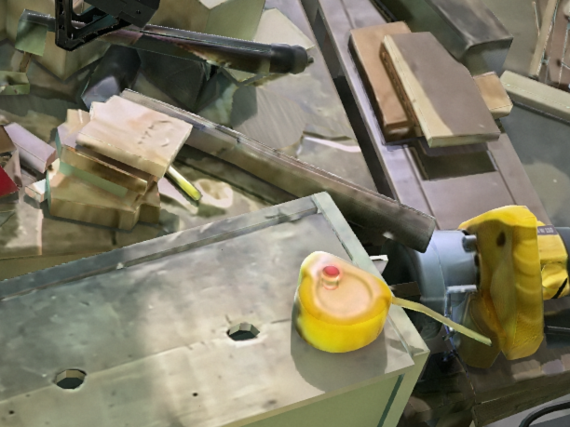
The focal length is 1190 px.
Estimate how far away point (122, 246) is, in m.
0.96
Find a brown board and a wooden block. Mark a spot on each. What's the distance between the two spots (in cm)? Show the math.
Brown board: at (446, 112), depth ≈ 149.3 cm
Wooden block: at (93, 198), depth ≈ 95.7 cm
Gap in the image plane ≈ 41.7 cm
Depth gap = 149.3 - 95.7 = 53.6 cm
Distance = √(gap in the image plane² + depth gap²) = √(41.7² + 53.6²) = 67.9 cm
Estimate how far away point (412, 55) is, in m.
1.55
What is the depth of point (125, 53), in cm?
106.2
